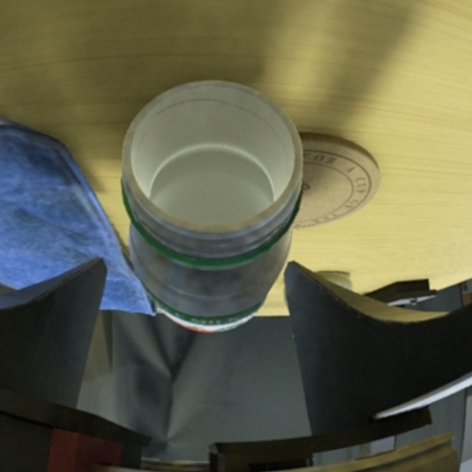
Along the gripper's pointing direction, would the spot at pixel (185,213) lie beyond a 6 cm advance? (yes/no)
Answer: No
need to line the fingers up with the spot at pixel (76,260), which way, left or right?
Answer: Left
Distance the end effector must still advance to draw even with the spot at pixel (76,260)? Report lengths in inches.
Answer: Approx. 2.1 in
